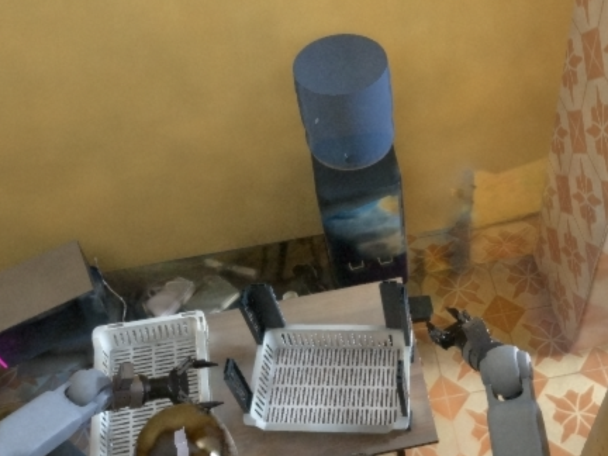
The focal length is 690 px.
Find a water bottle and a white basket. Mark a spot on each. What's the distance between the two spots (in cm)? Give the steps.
Water bottle: at (339, 135), depth ≈ 191.3 cm
White basket: at (320, 428), depth ≈ 175.3 cm
Gap in the image plane ≈ 75.7 cm
Depth gap = 191.3 - 175.3 = 16.0 cm
Distance = √(gap in the image plane² + depth gap²) = √(75.7² + 16.0²) = 77.4 cm
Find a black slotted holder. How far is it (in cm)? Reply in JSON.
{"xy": [397, 320], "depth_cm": 184.9}
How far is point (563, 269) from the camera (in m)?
2.59
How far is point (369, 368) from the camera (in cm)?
190.3
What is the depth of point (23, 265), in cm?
233.3
